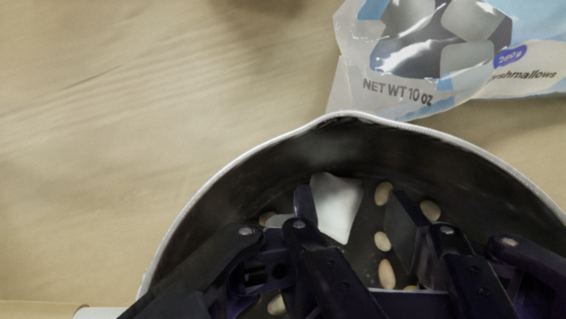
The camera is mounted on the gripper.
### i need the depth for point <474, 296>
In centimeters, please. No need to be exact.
In this image, the depth of point <474, 296> is roughly 8 cm.

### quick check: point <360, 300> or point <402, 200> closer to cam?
Of point <360, 300> and point <402, 200>, the lower depth value goes to point <360, 300>.

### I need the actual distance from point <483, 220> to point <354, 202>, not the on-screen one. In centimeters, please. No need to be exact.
A straight line from point <483, 220> to point <354, 202> would be 6 cm long.

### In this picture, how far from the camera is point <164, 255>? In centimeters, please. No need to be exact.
In camera coordinates, point <164, 255> has a depth of 14 cm.

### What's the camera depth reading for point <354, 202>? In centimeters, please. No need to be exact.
The camera's distance to point <354, 202> comes out to 17 cm.

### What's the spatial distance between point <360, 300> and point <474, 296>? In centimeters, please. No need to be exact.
Taking depth into account, point <360, 300> and point <474, 296> are 3 cm apart.

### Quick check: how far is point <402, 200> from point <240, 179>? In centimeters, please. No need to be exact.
The direct distance between point <402, 200> and point <240, 179> works out to 7 cm.

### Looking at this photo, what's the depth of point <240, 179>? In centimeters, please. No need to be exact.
The depth of point <240, 179> is 16 cm.

